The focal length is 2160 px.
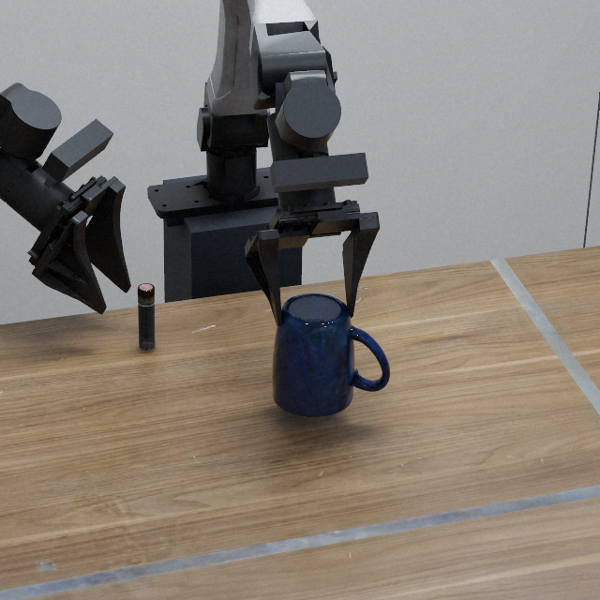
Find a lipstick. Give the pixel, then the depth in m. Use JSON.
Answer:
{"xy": [147, 296], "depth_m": 2.314}

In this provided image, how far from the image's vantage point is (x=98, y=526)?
207.8cm

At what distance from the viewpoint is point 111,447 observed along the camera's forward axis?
7.191 feet

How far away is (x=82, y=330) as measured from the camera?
2.384m

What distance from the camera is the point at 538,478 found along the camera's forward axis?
216.1 cm

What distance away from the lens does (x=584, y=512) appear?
2114mm

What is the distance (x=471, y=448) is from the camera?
2204mm

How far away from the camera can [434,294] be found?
2.466m

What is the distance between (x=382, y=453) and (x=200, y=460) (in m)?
0.186

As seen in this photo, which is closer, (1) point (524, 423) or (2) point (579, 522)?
(2) point (579, 522)

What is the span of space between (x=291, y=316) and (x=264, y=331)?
0.752ft

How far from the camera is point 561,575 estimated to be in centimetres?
202.8

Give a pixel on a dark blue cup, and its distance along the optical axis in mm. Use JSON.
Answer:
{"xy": [307, 363], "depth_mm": 2165}

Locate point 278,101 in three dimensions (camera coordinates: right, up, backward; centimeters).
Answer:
(-2.1, 19.6, -212.8)

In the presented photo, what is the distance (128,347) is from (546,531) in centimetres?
53.1

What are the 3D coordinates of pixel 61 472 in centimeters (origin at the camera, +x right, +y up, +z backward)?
(-23.8, -17.2, -215.2)

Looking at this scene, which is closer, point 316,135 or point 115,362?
point 316,135

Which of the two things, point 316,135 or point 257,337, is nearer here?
point 316,135

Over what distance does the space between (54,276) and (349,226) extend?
368 mm
